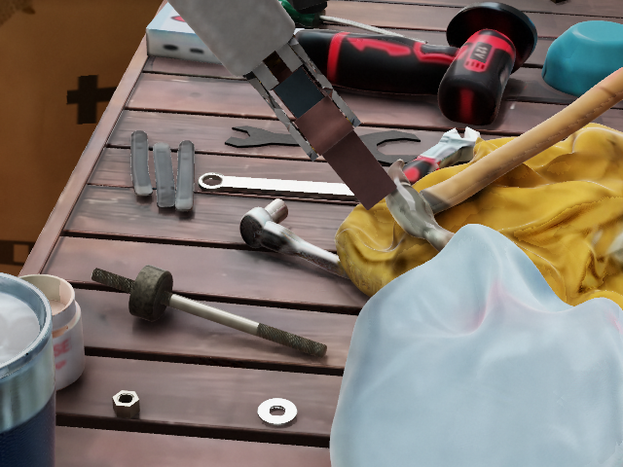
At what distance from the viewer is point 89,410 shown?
83.5 centimetres

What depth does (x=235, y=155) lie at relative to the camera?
1127 mm

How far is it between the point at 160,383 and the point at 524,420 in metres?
0.317

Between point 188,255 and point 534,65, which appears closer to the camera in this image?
point 188,255

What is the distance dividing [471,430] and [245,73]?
0.203 m

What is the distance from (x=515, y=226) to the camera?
928 millimetres

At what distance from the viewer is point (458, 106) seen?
1171 millimetres

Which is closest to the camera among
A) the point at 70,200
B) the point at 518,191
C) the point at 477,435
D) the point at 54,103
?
the point at 477,435

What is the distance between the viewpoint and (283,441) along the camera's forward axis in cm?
82.6

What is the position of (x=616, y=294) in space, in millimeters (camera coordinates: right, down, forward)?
(209, 42, 913)

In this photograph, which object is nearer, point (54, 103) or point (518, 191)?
point (518, 191)

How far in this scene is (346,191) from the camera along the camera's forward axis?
41.79 inches

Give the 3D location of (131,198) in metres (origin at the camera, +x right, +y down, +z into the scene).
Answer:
(-0.142, -0.027, 1.056)

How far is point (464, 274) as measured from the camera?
2.313ft

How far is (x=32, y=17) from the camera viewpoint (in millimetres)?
1905

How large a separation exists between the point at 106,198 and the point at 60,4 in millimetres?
905

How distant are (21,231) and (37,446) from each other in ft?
4.943
